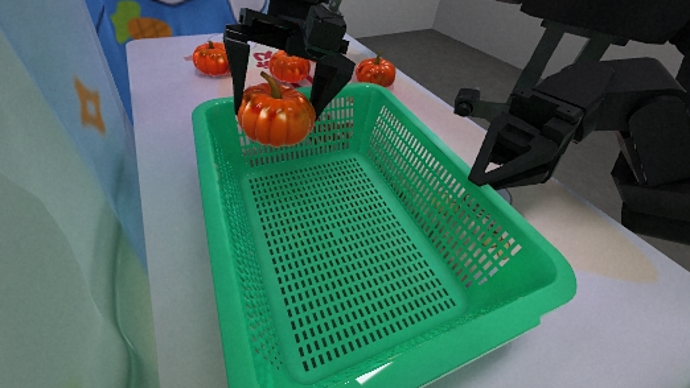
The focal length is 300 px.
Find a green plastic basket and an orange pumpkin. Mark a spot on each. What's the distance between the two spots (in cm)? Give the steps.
Green plastic basket: at (514, 313), depth: about 21.0 cm
Orange pumpkin: at (284, 112), depth: about 30.3 cm
Offset across the image: about 23.4 cm
Depth offset = 30.3 - 21.0 = 9.3 cm
Distance = sqrt(offset across the image^2 + depth offset^2) = sqrt(23.4^2 + 9.3^2) = 25.2 cm
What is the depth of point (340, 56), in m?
0.308
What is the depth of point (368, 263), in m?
0.345
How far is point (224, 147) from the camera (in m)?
0.393
